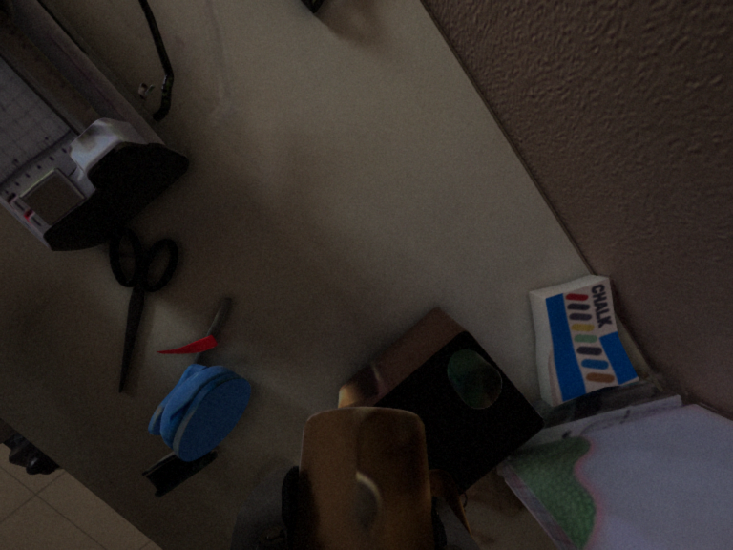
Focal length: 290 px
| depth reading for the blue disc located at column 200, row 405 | 10.0 in |
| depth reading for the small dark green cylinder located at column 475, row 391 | 8.4 in |
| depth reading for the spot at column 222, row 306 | 11.6 in |
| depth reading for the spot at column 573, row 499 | 9.4 in |
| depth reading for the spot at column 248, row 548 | 4.2 in |
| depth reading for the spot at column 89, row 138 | 7.6 in |
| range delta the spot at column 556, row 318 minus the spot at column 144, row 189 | 2.3 in |
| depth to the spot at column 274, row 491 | 4.6 in |
